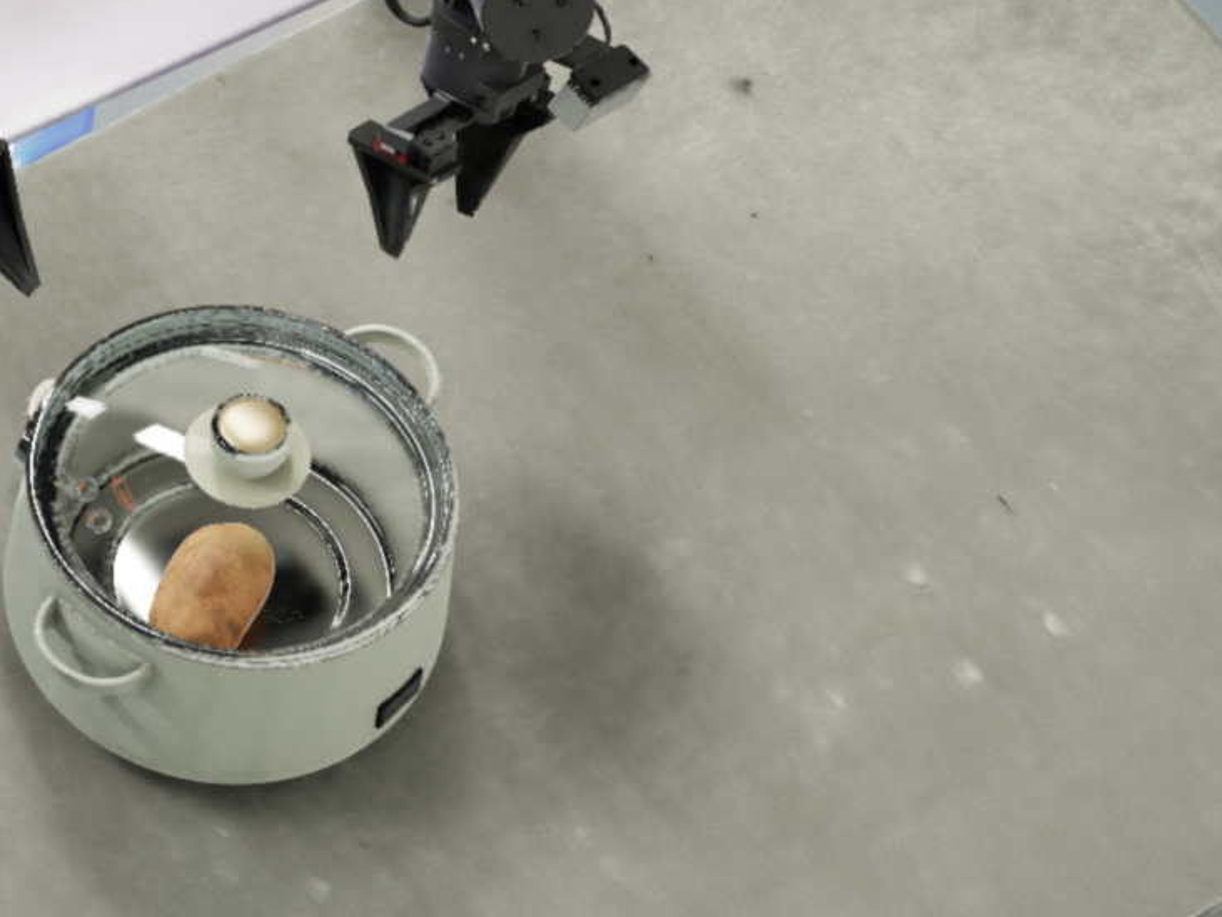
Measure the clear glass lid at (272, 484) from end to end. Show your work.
Actual size ≈ 23.7 cm
Endpoints: (27, 484), (457, 484)
Size in the image = 457 − 27 = 430 px
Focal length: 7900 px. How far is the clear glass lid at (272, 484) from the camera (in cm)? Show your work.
Distance from the camera = focal length × actual size / size in the image = 7900 × 23.7 / 430 = 435.4 cm
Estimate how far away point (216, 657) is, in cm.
424.6
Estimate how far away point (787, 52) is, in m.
4.728
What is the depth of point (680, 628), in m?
4.467
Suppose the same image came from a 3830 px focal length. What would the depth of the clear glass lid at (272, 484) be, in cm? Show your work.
Distance from the camera = focal length × actual size / size in the image = 3830 × 23.7 / 430 = 211.1 cm
